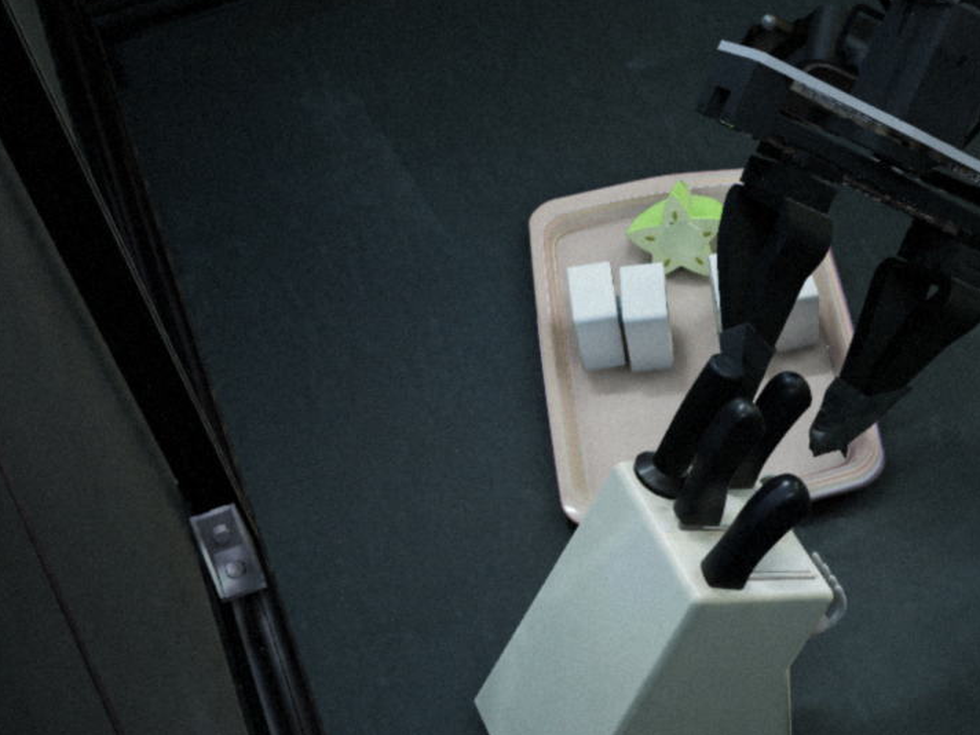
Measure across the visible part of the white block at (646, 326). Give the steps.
Physical size ≈ 5.1 cm
Edge pixels: (639, 264), (651, 370)
Size in the image = √((651 - 639)² + (370 - 264)²) = 107 px
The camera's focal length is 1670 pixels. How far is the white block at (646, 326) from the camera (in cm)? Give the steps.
Distance = focal length · physical size / size in the image = 1670 · 5.1 / 107 = 79.6 cm
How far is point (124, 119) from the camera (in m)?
0.936
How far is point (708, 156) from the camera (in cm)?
90.4
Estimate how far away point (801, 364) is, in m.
0.806
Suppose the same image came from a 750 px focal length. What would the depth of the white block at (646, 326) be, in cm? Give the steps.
Distance = focal length · physical size / size in the image = 750 · 5.1 / 107 = 35.7 cm
